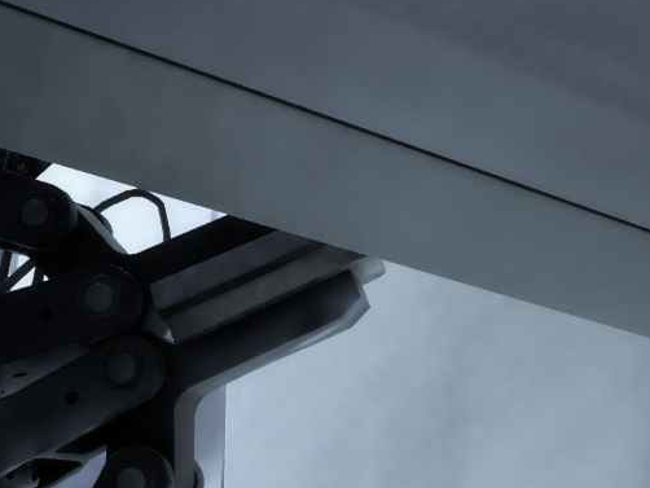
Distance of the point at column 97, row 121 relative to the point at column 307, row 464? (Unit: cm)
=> 30 cm.
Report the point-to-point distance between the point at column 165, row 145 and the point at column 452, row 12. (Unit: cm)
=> 4 cm.
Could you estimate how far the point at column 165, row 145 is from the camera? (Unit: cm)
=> 18 cm.
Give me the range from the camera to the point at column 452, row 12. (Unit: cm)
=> 15 cm.
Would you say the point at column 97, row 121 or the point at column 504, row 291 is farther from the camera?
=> The point at column 504, row 291.
